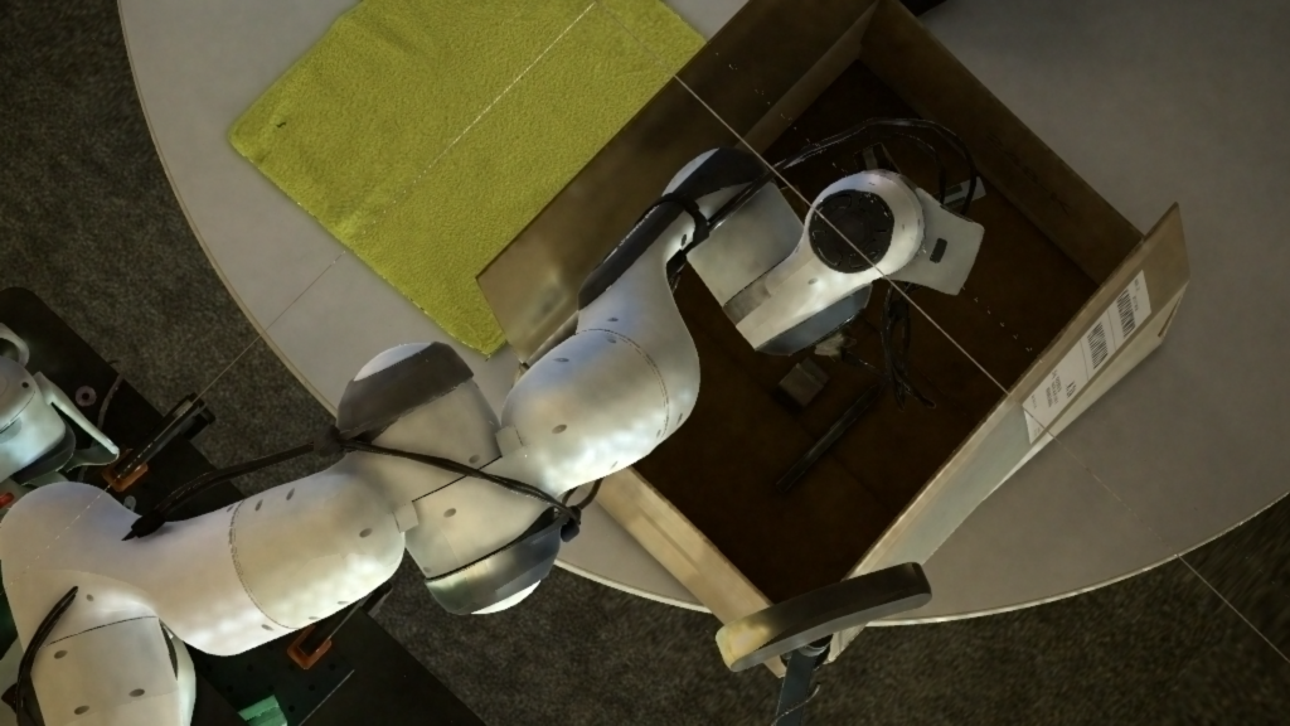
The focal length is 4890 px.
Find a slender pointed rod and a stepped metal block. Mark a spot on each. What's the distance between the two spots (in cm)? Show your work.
Slender pointed rod: at (834, 434), depth ≈ 444.0 cm
Stepped metal block: at (809, 372), depth ≈ 445.8 cm
Gap in the image plane ≈ 6.0 cm
Depth gap = 445.8 - 444.0 = 1.8 cm
Total distance = √(gap in the image plane² + depth gap²) = √(6.0² + 1.8²) = 6.3 cm
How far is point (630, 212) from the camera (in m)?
4.160
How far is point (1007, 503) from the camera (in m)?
4.455
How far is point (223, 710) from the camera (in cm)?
424.0
